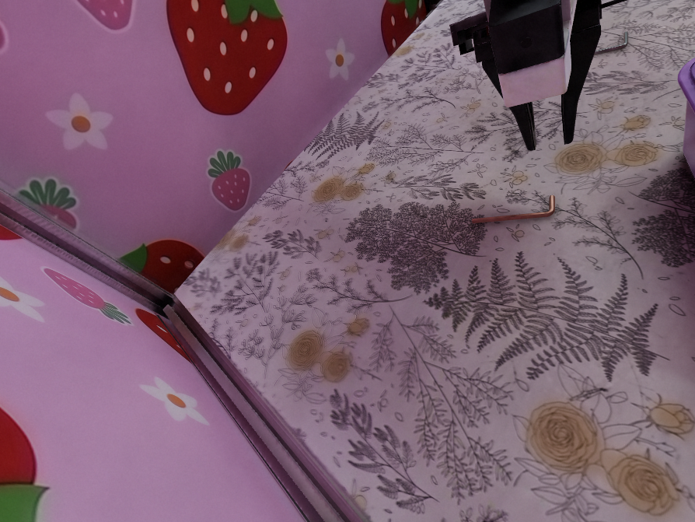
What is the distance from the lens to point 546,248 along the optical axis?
0.30m

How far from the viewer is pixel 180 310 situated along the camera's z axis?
1.775 feet

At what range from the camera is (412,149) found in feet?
1.50

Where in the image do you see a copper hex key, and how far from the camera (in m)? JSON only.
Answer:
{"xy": [547, 214], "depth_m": 0.315}

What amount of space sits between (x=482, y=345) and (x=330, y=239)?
8.31 inches

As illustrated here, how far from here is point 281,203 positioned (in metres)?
0.53

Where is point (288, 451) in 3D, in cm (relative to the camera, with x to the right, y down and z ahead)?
(-5.0, 16.1, 32.9)

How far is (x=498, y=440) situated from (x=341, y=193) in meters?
0.32

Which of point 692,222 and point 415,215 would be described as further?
point 415,215

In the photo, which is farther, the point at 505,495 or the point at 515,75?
the point at 505,495

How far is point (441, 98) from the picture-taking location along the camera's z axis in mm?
491

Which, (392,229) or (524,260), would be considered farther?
(392,229)

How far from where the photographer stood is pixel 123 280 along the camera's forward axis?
531mm

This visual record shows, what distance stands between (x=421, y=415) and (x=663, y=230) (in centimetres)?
21.6

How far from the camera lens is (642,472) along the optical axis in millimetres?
202

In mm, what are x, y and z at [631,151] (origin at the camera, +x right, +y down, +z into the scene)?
(238, -92, 316)

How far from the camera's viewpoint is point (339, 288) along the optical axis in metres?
0.38

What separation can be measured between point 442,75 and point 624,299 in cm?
39.0
